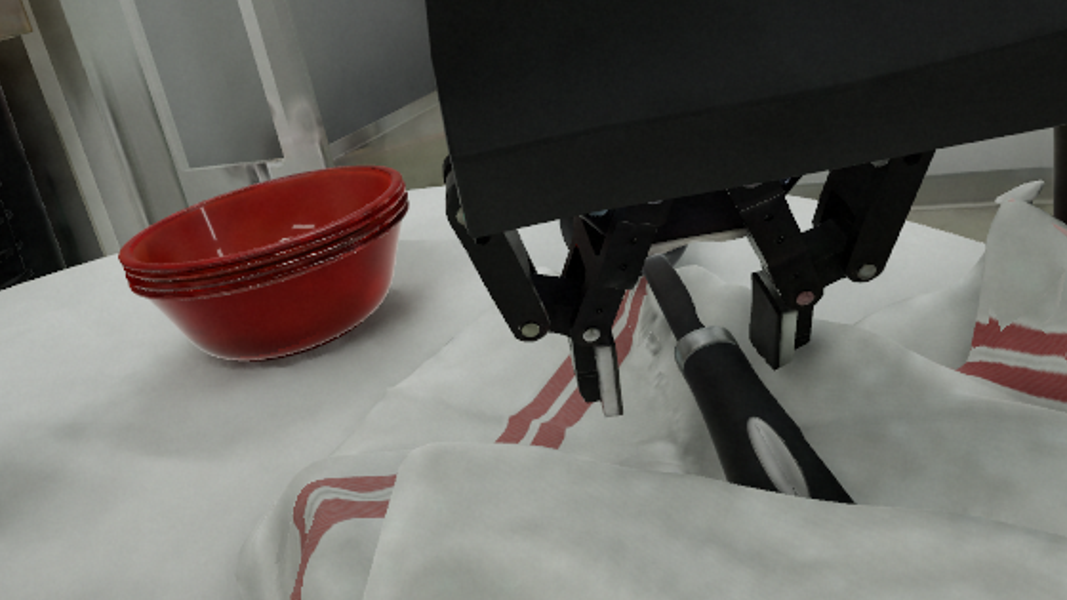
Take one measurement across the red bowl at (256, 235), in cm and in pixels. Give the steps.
True size ≈ 15.5 cm
Opposite edges: (118, 260), (401, 179)
Apparent size = √((401 - 118)² + (260 - 179)²) = 294 px
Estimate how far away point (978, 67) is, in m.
0.093
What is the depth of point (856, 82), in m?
0.092
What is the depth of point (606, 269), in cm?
21.5
